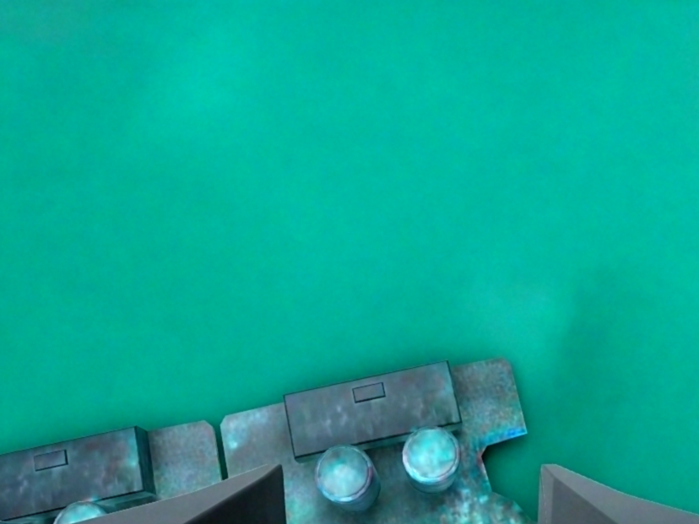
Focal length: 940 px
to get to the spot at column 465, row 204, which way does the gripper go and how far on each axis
0.4 inches to the right / 1.5 inches up / 2.2 inches forward
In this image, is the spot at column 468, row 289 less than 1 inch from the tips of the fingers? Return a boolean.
False
